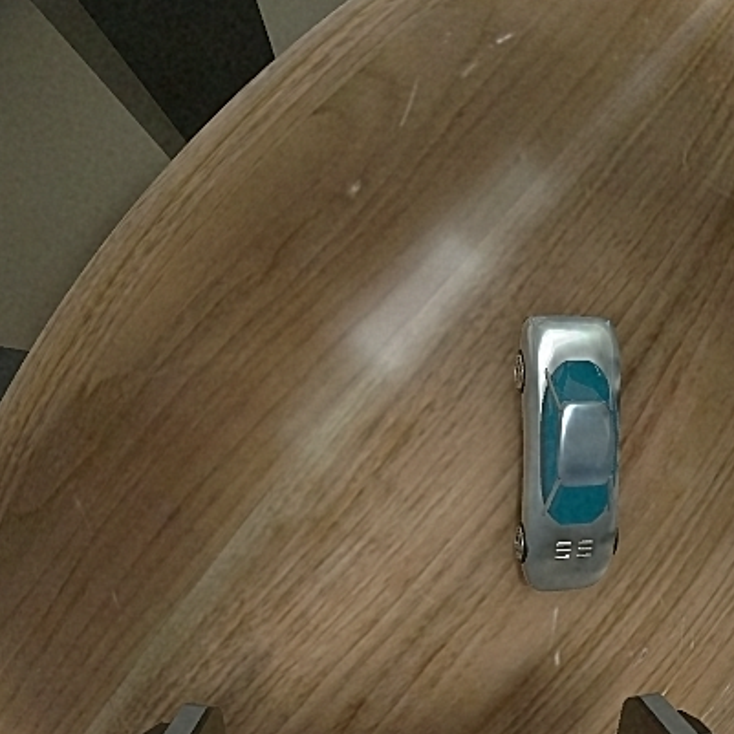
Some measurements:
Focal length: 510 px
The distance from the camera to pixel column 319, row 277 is 0.166 m.
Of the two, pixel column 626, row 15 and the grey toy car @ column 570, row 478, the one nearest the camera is the grey toy car @ column 570, row 478.
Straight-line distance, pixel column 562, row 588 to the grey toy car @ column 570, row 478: 0.041 m.
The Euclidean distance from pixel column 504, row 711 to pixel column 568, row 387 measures 0.118 m.
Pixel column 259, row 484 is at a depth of 0.161 m.
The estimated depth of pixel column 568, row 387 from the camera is 0.141 m.
